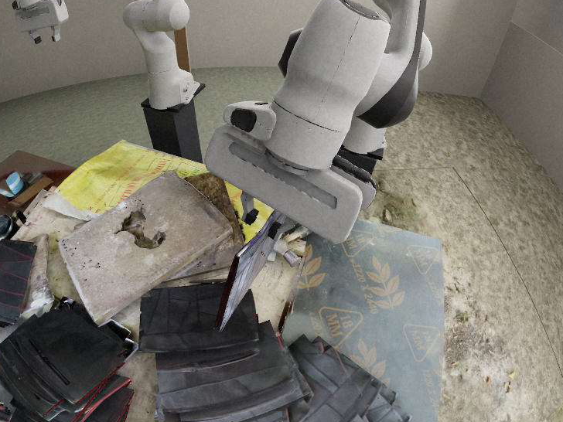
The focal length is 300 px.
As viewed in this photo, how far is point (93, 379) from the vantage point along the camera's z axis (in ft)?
1.193

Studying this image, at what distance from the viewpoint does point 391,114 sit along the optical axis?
0.344m

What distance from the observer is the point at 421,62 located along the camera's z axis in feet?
2.024

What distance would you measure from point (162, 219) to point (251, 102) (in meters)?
0.408

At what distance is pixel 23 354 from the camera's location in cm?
34.5

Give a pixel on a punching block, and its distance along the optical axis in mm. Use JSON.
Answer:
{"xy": [179, 210], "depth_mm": 659}

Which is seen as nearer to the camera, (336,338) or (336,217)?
(336,217)

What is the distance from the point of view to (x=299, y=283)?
59.3 cm

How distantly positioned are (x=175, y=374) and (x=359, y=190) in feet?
1.268

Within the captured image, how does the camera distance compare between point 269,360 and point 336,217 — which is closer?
point 336,217

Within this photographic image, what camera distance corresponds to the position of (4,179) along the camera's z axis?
1.284m

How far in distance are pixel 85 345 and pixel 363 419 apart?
1.611 ft

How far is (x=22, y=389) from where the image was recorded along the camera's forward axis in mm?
299

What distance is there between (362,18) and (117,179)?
2.551 feet

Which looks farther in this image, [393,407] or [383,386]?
[383,386]

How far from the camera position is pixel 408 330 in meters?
0.531

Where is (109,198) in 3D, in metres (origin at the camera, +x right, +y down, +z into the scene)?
(-0.457, -0.035, 0.713)

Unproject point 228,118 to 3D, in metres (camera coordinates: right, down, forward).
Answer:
(-0.058, -0.102, 0.319)
